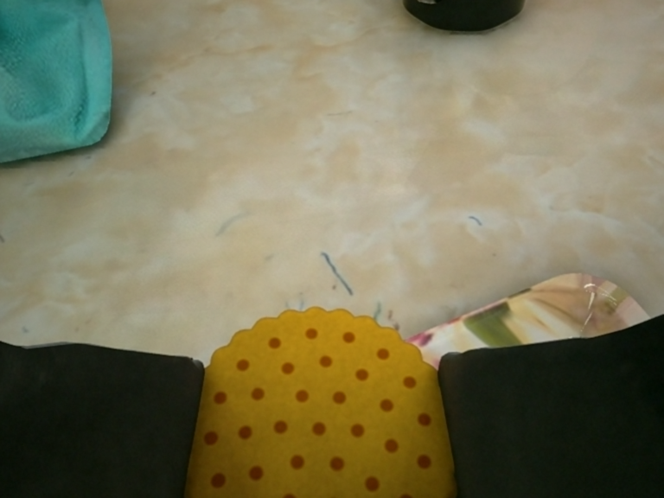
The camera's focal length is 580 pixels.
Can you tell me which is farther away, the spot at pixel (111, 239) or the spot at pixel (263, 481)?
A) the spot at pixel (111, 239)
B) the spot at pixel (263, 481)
A

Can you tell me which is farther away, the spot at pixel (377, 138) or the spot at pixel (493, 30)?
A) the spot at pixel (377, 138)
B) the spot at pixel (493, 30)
B

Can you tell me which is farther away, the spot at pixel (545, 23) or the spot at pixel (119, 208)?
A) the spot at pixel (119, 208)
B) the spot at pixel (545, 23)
B

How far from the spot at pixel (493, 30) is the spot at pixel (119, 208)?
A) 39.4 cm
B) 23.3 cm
B

